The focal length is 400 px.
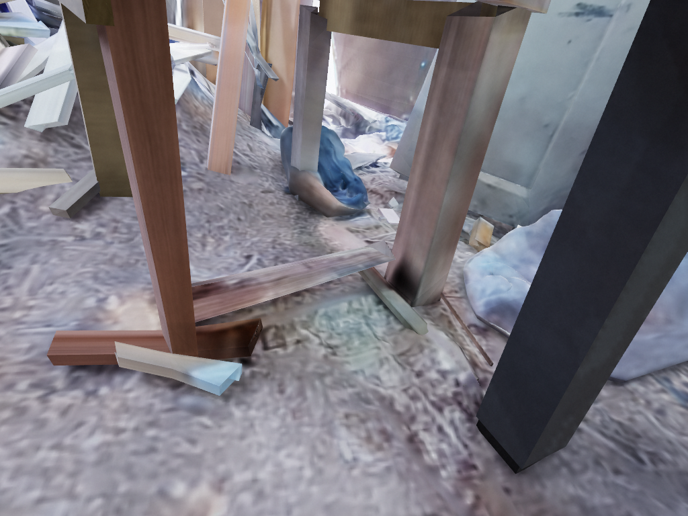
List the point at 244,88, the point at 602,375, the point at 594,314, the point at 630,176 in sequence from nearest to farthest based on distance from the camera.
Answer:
the point at 630,176 → the point at 594,314 → the point at 602,375 → the point at 244,88

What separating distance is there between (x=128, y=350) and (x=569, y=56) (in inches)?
29.65

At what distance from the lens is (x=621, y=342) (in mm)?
288

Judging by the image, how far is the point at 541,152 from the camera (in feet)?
2.229

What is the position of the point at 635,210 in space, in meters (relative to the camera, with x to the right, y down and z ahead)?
(0.167, -0.027, 0.231)

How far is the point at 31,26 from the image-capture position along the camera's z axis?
26.58 inches

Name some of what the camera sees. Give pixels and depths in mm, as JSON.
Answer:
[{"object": "dark blue bag", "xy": [336, 183], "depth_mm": 757}, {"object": "small wood offcut", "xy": [486, 230], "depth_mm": 691}]

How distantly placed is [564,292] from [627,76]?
136mm

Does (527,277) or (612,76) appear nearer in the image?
(527,277)

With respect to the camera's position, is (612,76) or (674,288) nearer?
(674,288)

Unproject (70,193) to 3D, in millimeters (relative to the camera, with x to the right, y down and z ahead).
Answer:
(-374, -89, 551)

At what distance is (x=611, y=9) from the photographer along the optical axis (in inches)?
24.60

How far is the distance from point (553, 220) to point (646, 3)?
1.140 feet

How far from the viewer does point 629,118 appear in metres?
0.227

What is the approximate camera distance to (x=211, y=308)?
407mm

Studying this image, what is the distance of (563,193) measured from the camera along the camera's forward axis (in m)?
0.643

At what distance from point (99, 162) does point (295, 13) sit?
719mm

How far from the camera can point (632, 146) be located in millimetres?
228
